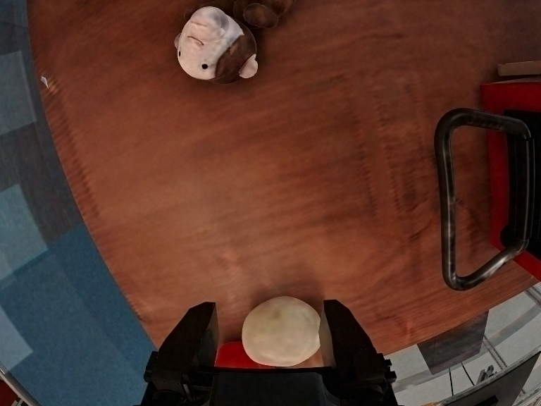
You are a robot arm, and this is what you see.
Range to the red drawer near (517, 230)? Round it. 5 in
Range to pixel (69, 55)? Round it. 5 in
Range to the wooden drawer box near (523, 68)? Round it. 4 in
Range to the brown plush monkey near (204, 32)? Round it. 4 in
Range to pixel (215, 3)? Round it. 4 in
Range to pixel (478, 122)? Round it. 4 in
